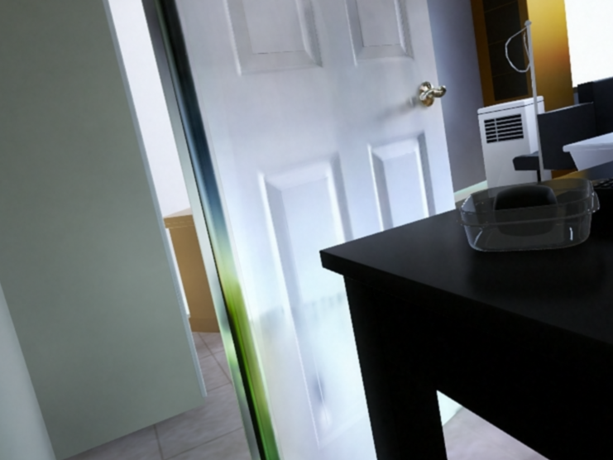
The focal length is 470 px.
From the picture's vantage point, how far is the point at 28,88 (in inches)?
53.31

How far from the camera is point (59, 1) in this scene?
1365 mm

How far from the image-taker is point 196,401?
1680mm

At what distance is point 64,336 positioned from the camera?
147.0 centimetres

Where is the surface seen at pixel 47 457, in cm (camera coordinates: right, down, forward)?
(-79.2, 69.4, 140.0)

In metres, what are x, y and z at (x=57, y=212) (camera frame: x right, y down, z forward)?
(-0.783, -0.056, 1.423)

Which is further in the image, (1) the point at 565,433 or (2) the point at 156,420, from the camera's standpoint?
(2) the point at 156,420

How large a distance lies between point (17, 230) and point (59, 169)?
0.23 metres

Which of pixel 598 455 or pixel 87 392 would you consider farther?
pixel 87 392

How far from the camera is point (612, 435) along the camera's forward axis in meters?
0.23

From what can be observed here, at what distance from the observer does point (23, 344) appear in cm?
142.2

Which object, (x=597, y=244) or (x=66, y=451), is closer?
(x=597, y=244)

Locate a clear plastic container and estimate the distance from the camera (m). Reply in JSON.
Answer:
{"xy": [545, 232], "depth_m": 0.325}

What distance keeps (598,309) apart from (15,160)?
1538 millimetres

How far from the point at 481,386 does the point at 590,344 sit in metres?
0.11

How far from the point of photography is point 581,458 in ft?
0.83

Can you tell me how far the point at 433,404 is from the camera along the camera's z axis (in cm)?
44.9

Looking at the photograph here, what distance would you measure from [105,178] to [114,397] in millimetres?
738
